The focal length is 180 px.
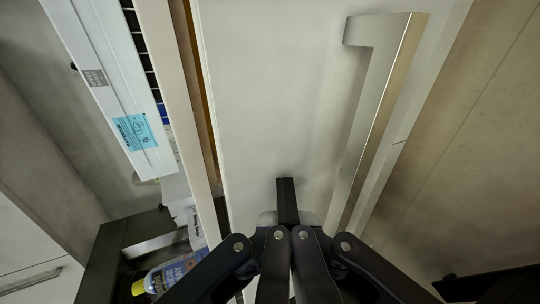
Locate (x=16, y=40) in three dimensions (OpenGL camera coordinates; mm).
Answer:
(-797, 348, -574)

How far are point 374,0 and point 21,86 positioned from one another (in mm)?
1061

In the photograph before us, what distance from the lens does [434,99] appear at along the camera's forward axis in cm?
67.1

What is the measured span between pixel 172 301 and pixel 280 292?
3.9cm

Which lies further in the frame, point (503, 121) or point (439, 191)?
point (439, 191)

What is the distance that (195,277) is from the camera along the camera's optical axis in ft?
0.238

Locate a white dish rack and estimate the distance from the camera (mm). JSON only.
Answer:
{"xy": [87, 43], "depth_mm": 314}

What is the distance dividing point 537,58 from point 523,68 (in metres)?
0.028

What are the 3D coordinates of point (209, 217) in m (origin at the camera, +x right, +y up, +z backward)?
(-0.142, -0.153, -0.430)

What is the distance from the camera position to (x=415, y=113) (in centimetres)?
63.5

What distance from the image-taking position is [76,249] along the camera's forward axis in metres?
0.709

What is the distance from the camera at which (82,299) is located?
23.71 inches

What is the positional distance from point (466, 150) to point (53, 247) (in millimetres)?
1448

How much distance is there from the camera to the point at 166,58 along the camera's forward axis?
0.810ft

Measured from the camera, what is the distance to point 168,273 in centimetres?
47.9

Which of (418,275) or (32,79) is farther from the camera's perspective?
(418,275)

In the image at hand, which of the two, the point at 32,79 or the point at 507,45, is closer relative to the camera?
the point at 507,45

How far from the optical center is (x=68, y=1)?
28.1 cm
